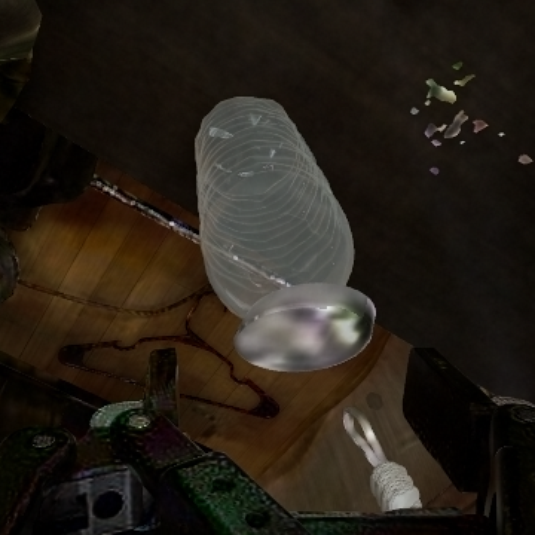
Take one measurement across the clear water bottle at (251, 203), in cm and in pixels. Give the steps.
Physical span ≈ 5.7 cm
Opposite edges: (200, 220), (326, 179)
Span in the image = √((326 - 200)² + (220 - 179)²) = 133 px
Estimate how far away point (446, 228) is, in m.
0.38
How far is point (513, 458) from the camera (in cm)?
9.5
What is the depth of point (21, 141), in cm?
66.3
